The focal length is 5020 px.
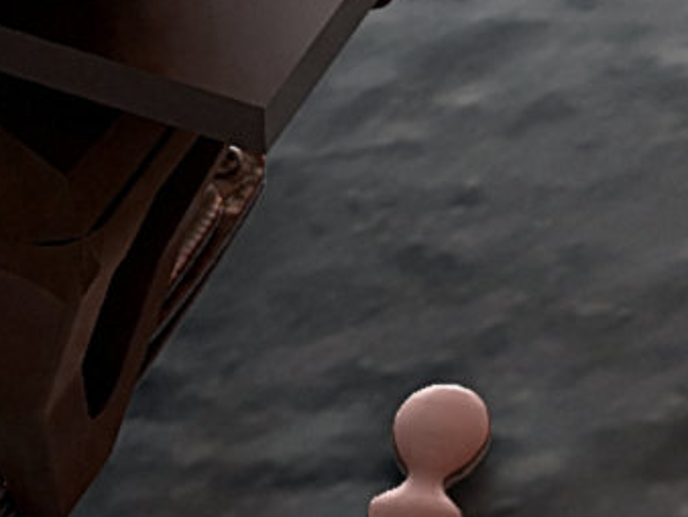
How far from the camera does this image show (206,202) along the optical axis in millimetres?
590

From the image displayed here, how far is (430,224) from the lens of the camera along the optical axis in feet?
2.009

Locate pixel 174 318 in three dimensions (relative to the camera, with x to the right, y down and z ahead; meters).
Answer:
(-0.020, 0.007, 0.582)

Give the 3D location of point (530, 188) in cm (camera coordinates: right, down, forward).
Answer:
(2.3, -0.9, 61.8)

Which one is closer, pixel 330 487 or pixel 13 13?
pixel 13 13

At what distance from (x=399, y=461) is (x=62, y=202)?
4.27 inches

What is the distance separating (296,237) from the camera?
611mm

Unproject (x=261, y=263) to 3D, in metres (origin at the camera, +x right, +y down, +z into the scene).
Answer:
(-0.010, 0.001, 0.607)

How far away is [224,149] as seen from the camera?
1.767ft

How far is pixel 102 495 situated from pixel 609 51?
0.100 metres

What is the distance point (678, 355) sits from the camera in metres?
0.596

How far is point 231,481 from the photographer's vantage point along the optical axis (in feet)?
1.903

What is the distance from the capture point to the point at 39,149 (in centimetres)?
47.8

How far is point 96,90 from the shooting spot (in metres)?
0.464

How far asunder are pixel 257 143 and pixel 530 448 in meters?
0.133

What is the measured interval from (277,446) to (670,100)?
0.258 ft

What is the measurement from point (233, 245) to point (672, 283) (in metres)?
0.053

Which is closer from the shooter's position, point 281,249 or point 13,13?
point 13,13

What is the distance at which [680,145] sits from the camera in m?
0.624
